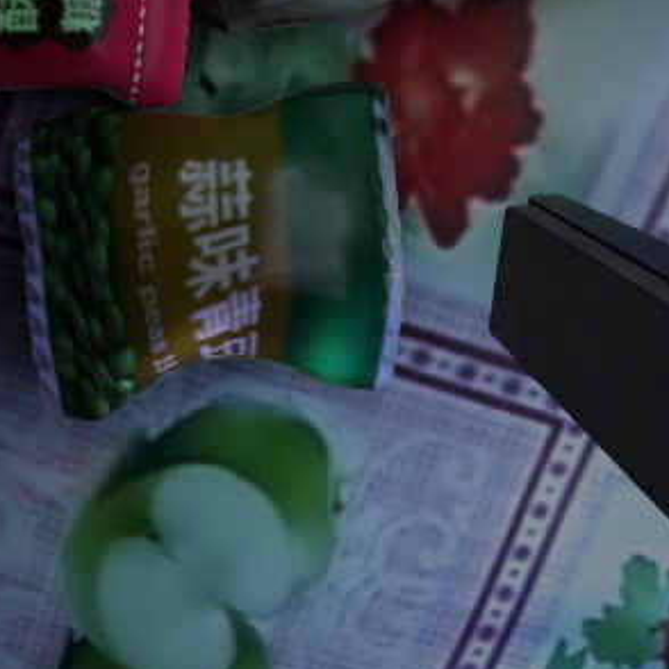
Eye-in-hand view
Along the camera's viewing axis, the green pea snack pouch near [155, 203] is 10 centimetres out.
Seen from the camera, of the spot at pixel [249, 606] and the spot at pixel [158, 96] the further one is the spot at pixel [249, 606].
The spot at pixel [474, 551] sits 15 centimetres from the camera.
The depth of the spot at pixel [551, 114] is 14 centimetres.
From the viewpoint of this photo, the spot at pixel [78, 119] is 11 centimetres away.
